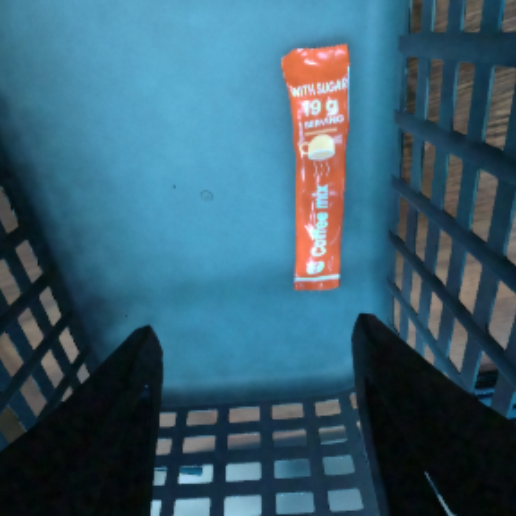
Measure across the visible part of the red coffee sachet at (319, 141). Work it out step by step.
Physical span ≈ 15.1 cm
Edge pixels: (315, 50), (328, 289)
Apparent span = √((328 − 315)² + (289 − 50)²) = 239 px
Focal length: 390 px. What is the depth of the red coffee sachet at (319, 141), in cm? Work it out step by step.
Distance = focal length × physical span / apparent span = 390 × 15.1 / 239 = 24.6 cm
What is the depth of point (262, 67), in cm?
21.5
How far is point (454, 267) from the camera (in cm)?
17.8
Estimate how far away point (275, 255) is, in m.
0.28
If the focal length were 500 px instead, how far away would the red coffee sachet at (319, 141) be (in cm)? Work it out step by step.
Distance = focal length × physical span / apparent span = 500 × 15.1 / 239 = 31.6 cm
